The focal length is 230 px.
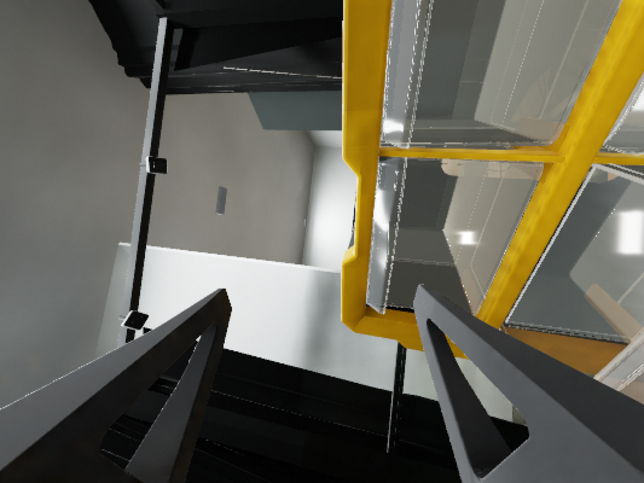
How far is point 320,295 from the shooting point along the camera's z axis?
1610mm

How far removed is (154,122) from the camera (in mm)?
1247

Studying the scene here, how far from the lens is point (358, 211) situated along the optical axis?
0.130 meters

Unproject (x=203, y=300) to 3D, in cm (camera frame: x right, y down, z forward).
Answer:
(-4.5, 2.3, 9.4)

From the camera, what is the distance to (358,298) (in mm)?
166

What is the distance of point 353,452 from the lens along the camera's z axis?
0.953 meters

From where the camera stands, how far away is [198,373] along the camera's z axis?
0.292 feet

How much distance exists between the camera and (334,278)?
160.3 centimetres

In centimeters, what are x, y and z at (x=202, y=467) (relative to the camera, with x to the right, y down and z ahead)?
(-50.3, 97.4, 102.4)

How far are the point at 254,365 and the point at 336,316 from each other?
60.1 centimetres

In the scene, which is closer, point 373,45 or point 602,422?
point 602,422

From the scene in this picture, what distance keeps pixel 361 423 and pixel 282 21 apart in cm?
195.9

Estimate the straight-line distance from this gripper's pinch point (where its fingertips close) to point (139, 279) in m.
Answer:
1.485

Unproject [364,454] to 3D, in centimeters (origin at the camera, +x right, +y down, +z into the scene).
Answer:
(18.0, 87.9, 94.5)

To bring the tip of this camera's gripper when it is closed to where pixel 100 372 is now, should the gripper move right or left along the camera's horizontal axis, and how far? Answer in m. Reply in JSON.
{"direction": "left", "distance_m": 0.052}

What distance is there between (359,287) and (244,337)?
176.7 cm

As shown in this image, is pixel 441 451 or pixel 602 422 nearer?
pixel 602 422

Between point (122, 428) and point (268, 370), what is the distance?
0.694 m

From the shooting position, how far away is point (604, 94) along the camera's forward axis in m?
0.085

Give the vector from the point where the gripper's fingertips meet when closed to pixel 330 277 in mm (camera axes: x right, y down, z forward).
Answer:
(69, 230, 1500)

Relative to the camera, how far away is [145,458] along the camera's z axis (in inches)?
2.98

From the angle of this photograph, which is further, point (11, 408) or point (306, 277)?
point (306, 277)

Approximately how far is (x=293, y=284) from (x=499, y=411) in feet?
4.759

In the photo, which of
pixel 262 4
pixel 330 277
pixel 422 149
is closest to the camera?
pixel 422 149

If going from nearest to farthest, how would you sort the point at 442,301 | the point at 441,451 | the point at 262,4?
the point at 442,301 < the point at 441,451 < the point at 262,4

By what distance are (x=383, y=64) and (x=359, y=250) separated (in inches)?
3.64

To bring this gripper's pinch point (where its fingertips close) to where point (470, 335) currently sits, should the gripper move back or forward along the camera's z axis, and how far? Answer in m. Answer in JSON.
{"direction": "back", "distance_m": 0.042}
